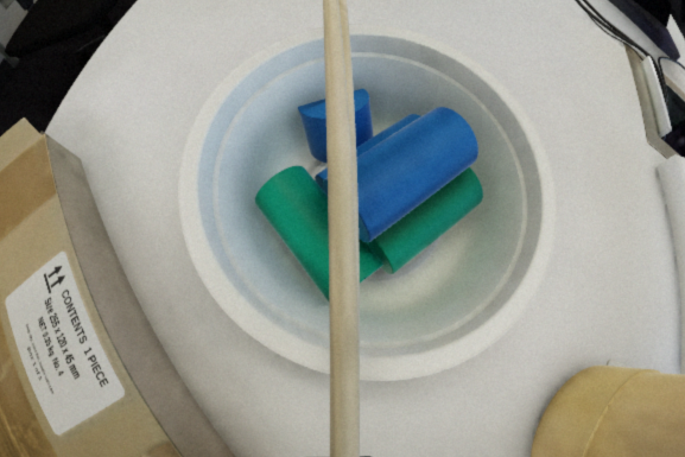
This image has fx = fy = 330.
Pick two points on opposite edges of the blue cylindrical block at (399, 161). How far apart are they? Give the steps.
True size ≈ 2.9 cm
Edges: (383, 140), (427, 199)
Size in pixels = sqrt((427 - 383)^2 + (199 - 140)^2) = 74 px
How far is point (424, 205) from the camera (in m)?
0.138
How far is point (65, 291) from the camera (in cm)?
12.3
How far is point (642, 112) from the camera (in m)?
0.191
